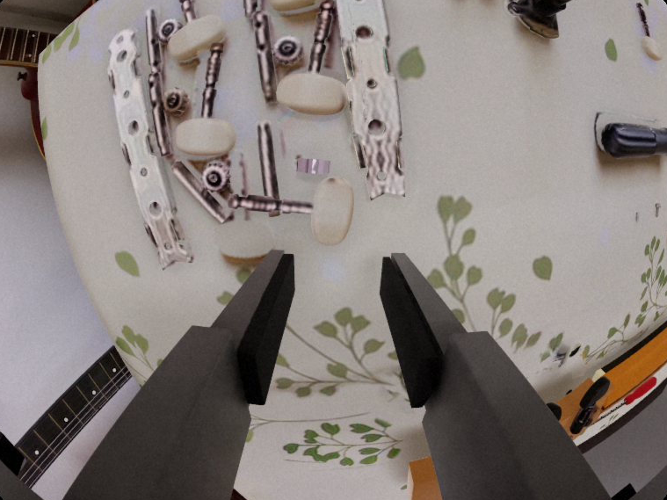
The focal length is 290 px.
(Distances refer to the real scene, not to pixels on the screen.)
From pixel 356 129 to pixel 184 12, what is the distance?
8.3 cm

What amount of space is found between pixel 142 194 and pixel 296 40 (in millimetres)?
81

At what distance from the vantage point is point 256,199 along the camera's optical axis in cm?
8.8

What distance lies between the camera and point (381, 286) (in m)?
0.081

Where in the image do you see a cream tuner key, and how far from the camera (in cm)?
(333, 227), 9.5 cm

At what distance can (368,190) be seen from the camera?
0.310ft

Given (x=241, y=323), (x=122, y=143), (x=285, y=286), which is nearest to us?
(x=241, y=323)

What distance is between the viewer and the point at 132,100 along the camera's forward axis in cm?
8.2

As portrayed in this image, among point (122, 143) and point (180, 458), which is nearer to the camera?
point (180, 458)

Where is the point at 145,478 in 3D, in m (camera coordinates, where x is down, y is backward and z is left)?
(0.019, -0.015, 0.016)

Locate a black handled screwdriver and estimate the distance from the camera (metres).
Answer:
(614, 139), 0.075 metres

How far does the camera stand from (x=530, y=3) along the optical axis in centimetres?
6.2

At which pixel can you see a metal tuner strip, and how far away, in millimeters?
[385,100], 84 millimeters

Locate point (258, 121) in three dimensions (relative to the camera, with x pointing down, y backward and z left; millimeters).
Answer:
(-43, -86, 25)

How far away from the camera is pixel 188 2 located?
6.9cm

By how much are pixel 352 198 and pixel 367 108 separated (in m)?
0.031

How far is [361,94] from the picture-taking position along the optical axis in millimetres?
84

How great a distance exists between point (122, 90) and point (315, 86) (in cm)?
8.0

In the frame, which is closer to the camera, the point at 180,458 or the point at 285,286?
the point at 180,458

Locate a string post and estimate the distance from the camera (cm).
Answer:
(267, 155), 9.0 cm

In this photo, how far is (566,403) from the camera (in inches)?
4.33
